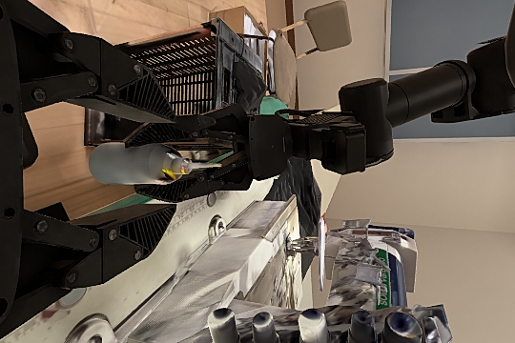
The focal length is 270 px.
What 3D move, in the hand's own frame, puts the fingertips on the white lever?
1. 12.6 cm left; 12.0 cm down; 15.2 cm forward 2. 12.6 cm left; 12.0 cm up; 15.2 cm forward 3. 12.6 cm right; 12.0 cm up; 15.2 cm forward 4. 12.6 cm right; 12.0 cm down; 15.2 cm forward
4
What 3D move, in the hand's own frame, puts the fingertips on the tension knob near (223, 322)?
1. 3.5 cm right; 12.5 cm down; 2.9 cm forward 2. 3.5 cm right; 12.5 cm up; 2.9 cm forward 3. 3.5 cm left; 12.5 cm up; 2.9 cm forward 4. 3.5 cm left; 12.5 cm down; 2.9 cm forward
1
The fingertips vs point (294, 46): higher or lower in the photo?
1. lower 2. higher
1
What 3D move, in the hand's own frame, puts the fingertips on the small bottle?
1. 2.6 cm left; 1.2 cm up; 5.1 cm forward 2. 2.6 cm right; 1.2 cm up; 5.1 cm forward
1
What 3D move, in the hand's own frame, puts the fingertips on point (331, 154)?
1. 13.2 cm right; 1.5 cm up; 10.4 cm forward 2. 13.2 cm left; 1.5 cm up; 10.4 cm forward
1
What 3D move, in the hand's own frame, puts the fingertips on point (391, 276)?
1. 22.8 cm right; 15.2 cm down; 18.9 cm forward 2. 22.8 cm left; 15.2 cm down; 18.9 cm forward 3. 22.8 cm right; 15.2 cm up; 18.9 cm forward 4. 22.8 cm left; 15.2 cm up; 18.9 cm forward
1
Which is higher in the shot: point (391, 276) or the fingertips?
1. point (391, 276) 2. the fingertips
2
